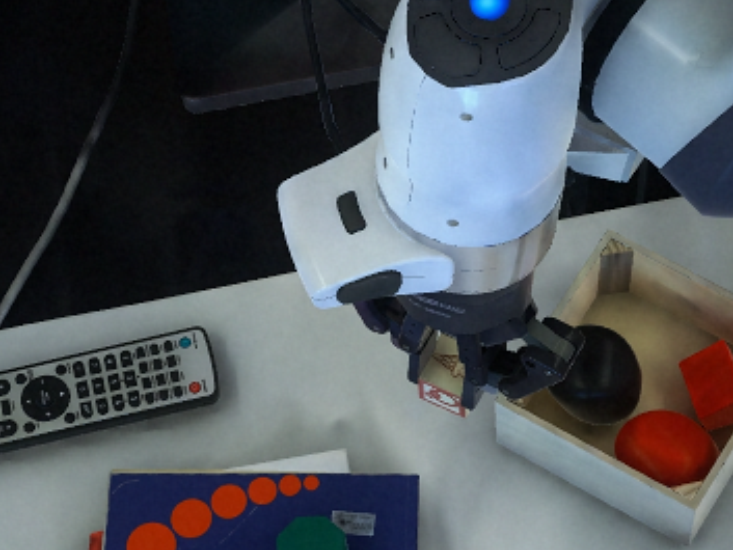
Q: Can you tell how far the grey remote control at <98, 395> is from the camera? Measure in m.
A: around 1.44 meters
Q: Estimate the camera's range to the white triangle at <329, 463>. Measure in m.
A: around 1.39 meters
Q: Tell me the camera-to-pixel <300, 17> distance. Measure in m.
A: around 1.40 meters
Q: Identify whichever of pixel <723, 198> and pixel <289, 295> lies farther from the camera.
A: pixel <289, 295>
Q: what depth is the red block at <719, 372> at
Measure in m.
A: around 1.40 meters
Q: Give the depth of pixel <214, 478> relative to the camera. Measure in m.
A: around 1.39 meters
